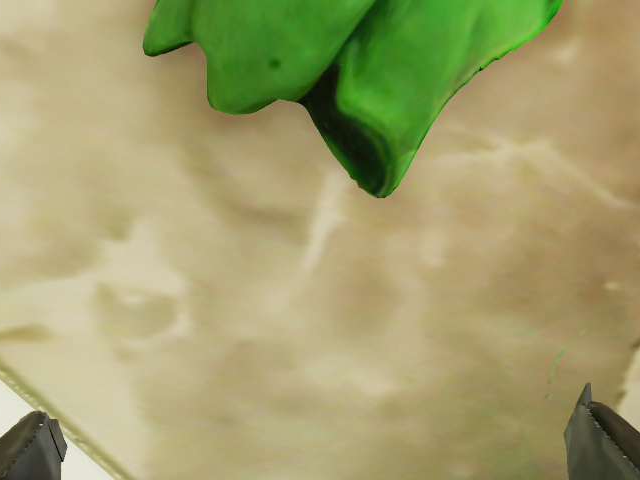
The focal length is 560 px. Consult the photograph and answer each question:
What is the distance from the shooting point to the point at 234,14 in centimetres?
21.1

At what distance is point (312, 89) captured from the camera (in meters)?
0.227

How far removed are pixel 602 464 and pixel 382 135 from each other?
0.502ft

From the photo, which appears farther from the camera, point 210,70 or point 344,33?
point 210,70

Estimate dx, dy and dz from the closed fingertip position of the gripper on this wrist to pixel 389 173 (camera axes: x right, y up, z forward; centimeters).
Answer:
(2.8, 6.1, 12.5)

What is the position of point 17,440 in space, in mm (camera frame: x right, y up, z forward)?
(-48, -32, 90)

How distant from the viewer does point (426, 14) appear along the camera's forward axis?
200 mm

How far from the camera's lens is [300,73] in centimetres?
21.4

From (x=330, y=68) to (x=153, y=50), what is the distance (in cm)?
7.1

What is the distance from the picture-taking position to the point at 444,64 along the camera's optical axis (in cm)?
20.7

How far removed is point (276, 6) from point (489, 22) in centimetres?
7.8

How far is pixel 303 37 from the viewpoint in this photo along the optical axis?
20.5 cm

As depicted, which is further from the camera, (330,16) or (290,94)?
(290,94)

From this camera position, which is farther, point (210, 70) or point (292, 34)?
point (210, 70)

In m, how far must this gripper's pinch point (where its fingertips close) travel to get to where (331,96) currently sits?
0.149

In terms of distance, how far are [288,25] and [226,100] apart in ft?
0.126

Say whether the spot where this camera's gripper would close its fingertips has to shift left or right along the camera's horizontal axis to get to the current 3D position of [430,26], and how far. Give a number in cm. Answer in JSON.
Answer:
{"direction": "right", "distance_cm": 4.0}

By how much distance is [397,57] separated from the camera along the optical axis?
206 mm

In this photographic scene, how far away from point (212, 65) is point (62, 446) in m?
0.161

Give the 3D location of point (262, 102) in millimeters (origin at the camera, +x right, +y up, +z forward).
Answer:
(-23, 56, 229)

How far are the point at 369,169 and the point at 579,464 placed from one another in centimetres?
14.9

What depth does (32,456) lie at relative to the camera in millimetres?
91

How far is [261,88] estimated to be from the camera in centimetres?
22.0

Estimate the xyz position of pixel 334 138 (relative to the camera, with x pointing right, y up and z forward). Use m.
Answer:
(0.006, 0.041, 0.225)

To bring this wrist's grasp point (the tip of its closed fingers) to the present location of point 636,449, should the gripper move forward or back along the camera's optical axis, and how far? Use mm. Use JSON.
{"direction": "back", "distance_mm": 17}
